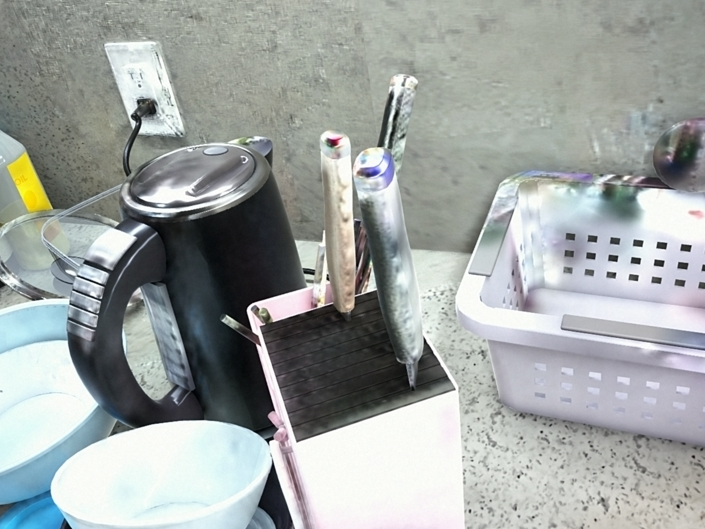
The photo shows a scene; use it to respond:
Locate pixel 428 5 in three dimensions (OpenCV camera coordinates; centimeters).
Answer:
(7.3, -24.5, 65.9)

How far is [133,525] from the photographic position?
417 millimetres

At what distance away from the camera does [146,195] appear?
534mm

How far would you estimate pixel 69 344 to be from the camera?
522 millimetres

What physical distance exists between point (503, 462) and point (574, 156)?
0.318 metres

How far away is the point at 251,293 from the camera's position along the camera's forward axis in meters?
0.559

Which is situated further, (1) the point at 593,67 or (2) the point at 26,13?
(2) the point at 26,13

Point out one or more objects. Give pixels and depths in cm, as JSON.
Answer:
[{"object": "beige handled knife", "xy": [335, 175], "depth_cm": 33.5}, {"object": "silvery-grey handled knife", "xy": [404, 311], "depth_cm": 31.7}, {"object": "white basket", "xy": [632, 385], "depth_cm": 55.1}]

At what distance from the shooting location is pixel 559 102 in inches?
26.66

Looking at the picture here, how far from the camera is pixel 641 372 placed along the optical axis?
21.15 inches

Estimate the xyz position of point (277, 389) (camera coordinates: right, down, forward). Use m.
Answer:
(-0.040, 0.067, 0.372)

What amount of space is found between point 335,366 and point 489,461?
0.885 feet

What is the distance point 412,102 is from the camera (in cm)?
49.3

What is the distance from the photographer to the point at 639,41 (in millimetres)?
621

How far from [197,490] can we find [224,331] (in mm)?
125

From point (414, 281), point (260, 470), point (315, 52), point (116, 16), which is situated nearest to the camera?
point (414, 281)

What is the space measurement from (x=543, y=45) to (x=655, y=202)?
0.598 ft

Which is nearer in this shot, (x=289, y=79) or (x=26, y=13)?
(x=289, y=79)
